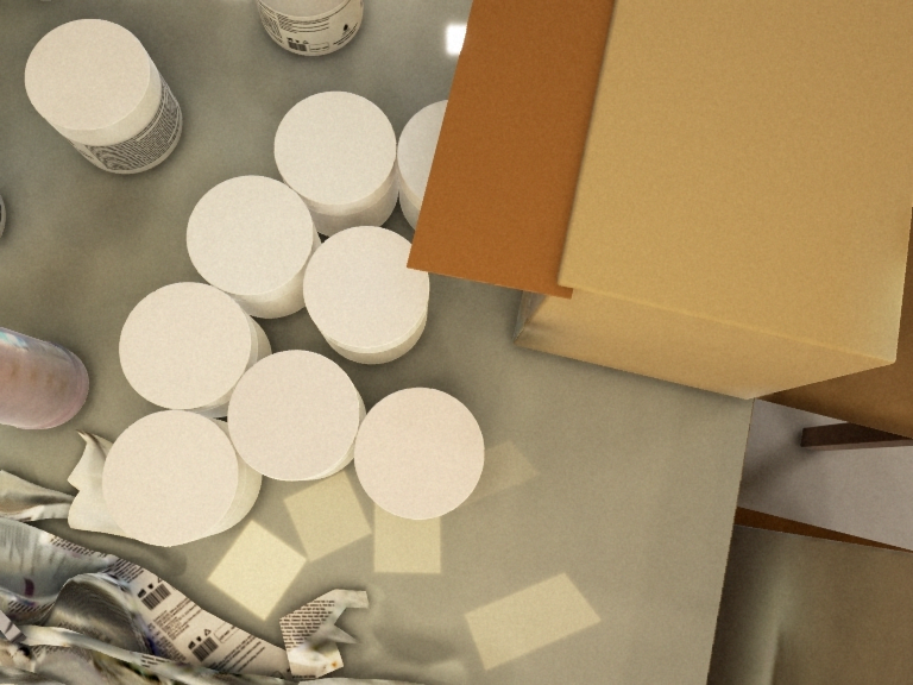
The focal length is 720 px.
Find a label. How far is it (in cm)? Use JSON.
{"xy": [307, 629], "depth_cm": 60.4}
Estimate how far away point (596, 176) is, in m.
0.477
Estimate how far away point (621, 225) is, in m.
0.471
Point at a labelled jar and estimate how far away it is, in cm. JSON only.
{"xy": [331, 32], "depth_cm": 68.1}
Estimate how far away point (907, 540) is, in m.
1.415
